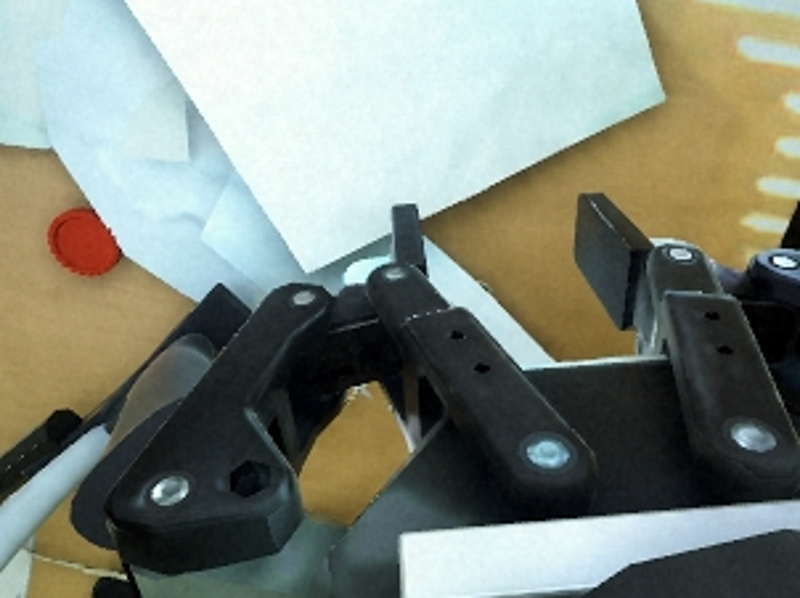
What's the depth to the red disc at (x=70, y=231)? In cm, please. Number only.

27.3

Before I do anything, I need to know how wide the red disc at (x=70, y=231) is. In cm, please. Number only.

3.2

